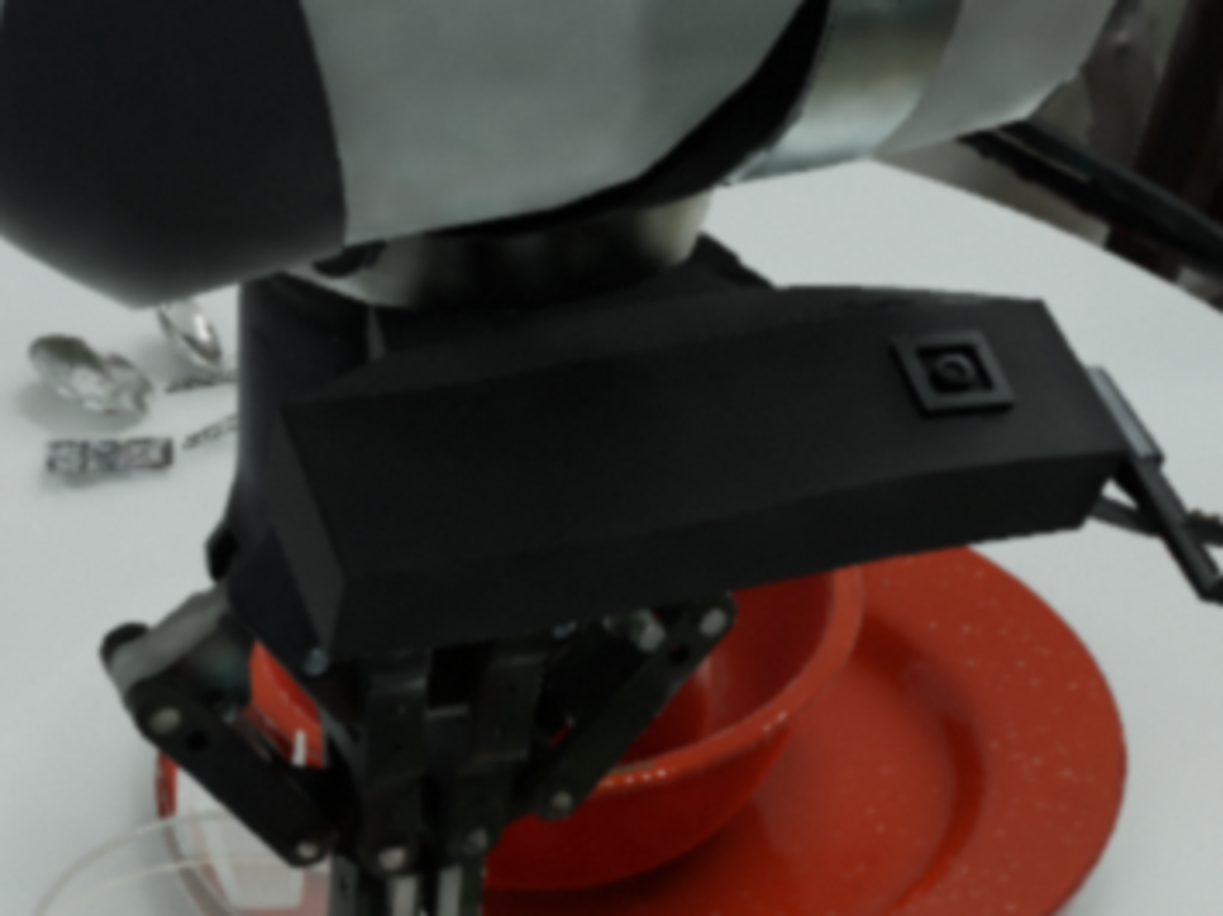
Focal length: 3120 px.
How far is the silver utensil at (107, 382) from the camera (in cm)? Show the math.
Actual size ≈ 4.7 cm
Edge pixels: (31, 344), (154, 406)
Apparent size = sqrt((154 - 31)^2 + (406 - 344)^2) = 138 px
Distance = focal length * actual size / apparent size = 3120 * 4.7 / 138 = 106.3 cm
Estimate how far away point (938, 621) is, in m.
0.885
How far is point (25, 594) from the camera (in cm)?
98.1
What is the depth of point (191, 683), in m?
0.586
